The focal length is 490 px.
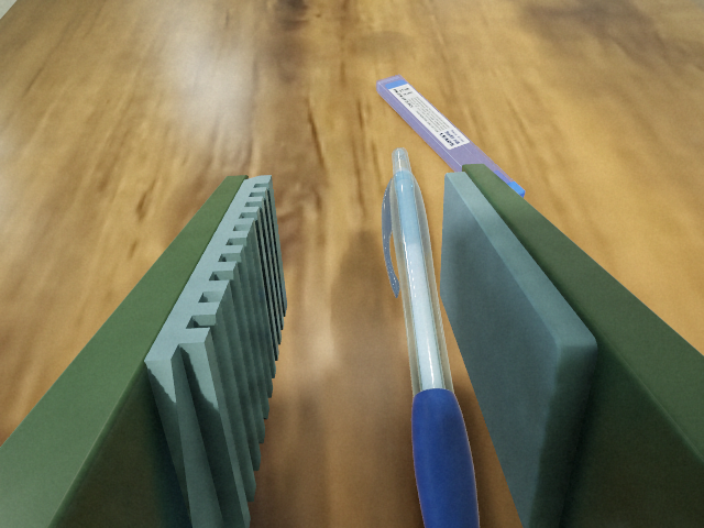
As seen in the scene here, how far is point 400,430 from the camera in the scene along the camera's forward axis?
109mm

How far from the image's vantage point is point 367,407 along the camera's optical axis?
113 mm

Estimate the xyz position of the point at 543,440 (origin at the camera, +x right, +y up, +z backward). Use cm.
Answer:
(1.6, -1.5, -4.2)

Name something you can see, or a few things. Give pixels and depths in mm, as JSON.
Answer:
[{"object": "blue mechanical pencil", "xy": [442, 463], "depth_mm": 93}, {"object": "purple pencil lead case", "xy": [422, 112], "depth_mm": 175}, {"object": "clear pencil end cap", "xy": [402, 153], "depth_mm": 157}]

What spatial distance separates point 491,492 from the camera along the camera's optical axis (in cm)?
10.1

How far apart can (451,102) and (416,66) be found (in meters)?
0.029

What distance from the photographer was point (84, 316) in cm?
13.1

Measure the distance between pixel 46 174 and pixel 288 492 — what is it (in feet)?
0.450

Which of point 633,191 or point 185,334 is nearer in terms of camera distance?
point 185,334

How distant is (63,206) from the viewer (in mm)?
158

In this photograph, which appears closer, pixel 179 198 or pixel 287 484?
pixel 287 484

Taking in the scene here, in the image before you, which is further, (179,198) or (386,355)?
(179,198)

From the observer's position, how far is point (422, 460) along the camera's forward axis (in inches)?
3.76

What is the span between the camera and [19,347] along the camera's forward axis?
0.126 meters

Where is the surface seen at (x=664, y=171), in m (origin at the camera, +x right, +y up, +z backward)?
(0.102, 0.030, -0.160)

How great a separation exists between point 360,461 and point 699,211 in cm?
12.6

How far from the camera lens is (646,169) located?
0.161 meters

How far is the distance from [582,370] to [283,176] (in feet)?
0.452
